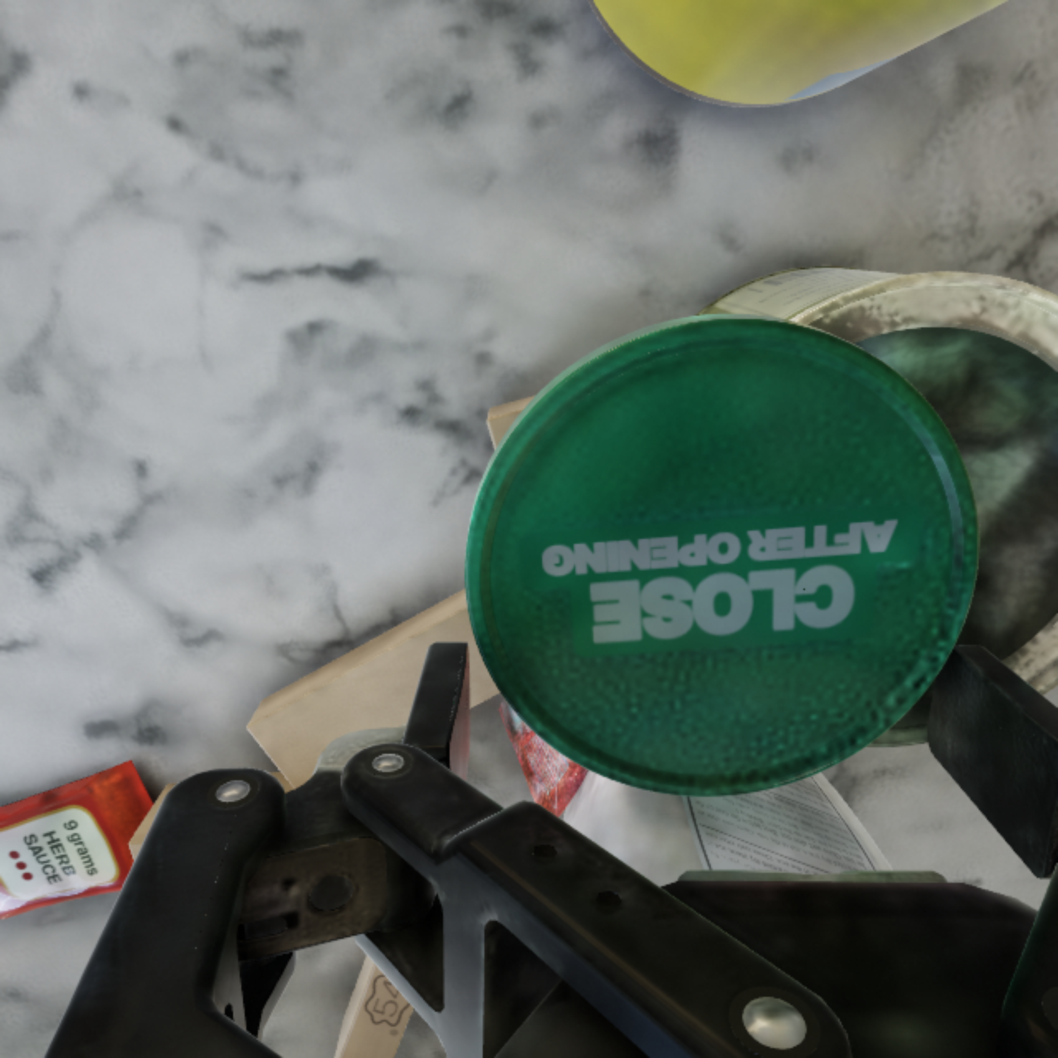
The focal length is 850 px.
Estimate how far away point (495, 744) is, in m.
0.231
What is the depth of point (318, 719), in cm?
21.2
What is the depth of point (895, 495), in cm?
13.8
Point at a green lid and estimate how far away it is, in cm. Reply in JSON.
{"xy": [721, 633], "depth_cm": 14.7}
